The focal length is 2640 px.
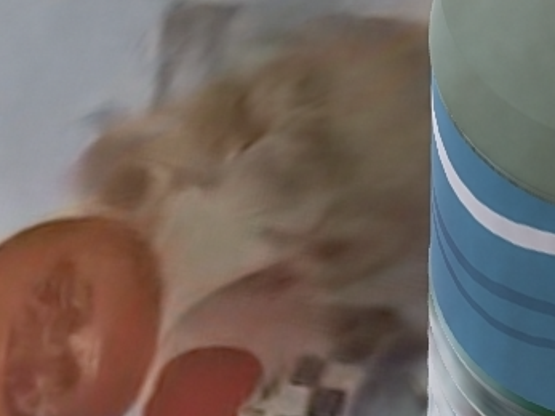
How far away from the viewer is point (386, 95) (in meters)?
0.535

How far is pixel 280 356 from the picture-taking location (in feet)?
1.659

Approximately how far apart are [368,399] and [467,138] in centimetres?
13.1

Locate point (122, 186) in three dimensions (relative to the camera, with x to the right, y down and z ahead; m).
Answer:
(-0.031, -0.004, 0.528)

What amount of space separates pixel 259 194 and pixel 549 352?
0.129 meters

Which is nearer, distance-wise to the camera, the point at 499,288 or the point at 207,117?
the point at 499,288

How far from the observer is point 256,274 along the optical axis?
0.516 m

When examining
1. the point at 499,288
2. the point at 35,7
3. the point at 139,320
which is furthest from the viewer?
the point at 35,7

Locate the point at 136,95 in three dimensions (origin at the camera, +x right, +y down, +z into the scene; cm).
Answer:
(-2.9, -2.3, 53.8)

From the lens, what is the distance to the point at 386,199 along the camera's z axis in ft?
1.716

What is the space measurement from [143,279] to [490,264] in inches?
5.21

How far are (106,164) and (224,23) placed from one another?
4.0 cm

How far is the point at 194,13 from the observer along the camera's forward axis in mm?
547

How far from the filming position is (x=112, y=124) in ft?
1.757

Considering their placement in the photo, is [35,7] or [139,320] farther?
[35,7]

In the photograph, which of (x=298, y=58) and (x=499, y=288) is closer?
(x=499, y=288)

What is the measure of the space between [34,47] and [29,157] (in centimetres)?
2.6

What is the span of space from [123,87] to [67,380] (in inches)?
2.65

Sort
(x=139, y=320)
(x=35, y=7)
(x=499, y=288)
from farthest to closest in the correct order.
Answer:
(x=35, y=7)
(x=139, y=320)
(x=499, y=288)

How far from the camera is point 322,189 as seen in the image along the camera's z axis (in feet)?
1.723

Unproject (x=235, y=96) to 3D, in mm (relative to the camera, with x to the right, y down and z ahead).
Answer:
(-8, -23, 537)

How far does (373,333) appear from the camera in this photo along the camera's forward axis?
1.665 feet

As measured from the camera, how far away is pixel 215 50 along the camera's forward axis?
0.543 meters
